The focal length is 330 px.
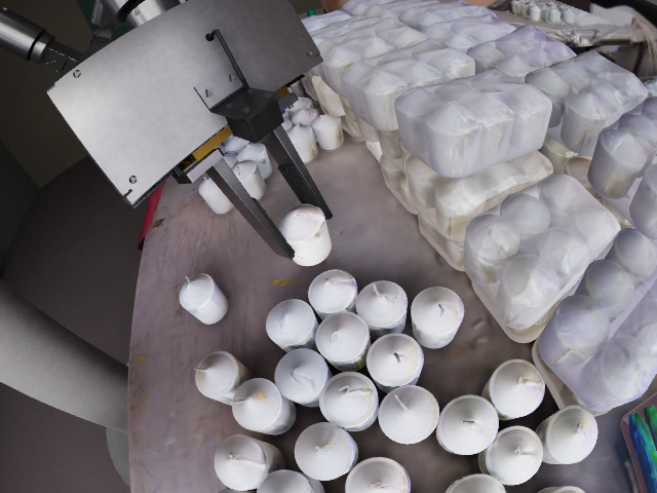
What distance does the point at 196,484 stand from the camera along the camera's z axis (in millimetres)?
204

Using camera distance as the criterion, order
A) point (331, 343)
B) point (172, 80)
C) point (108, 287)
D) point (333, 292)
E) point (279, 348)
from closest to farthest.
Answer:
point (172, 80), point (331, 343), point (333, 292), point (279, 348), point (108, 287)

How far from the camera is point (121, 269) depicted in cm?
159.6

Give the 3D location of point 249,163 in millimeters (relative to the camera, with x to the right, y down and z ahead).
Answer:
(-92, -97, 373)

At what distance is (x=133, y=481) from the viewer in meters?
0.209

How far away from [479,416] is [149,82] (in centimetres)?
26.7

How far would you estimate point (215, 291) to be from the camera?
281 mm

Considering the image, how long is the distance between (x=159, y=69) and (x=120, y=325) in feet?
5.185

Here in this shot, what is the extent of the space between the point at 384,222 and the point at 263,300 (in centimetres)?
14.0

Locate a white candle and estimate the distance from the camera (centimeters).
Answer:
(395, 352), 19.4 centimeters

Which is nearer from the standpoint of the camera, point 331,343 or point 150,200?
point 331,343

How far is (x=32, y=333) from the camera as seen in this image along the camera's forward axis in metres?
0.370

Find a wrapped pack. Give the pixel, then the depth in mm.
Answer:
(536, 235), 174 mm

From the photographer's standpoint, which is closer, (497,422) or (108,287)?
(497,422)

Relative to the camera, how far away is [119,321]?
1365 millimetres

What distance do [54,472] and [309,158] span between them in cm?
176.5

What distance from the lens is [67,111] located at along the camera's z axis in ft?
0.405

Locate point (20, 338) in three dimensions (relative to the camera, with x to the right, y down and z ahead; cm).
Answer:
(-47.9, 14.3, 34.2)

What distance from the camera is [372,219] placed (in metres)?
0.333
